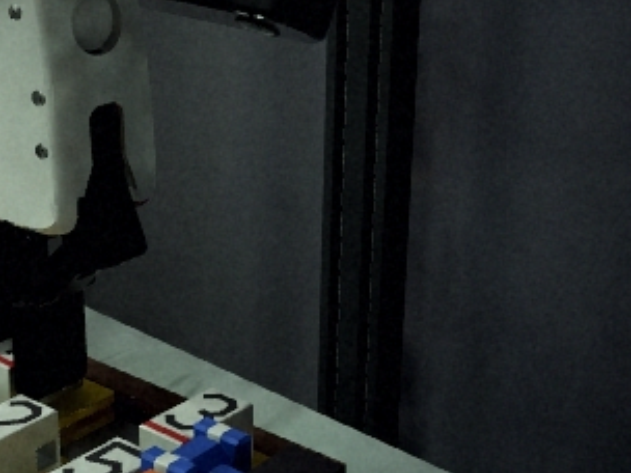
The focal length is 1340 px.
Which sits further from the lens, pixel <1, 428> or pixel <312, 100>? Tell me briefly. -> Pixel <312, 100> lies farther out.
does pixel <470, 28> sit closer to the lens than pixel <167, 162> does
Yes or no? -> Yes.
Is pixel <30, 264> more in the foreground than pixel <297, 229>? Yes or no? -> Yes.
At what distance from the camera does pixel <194, 104> appear? Tell me briefly. -> Somewhere near 755 millimeters.
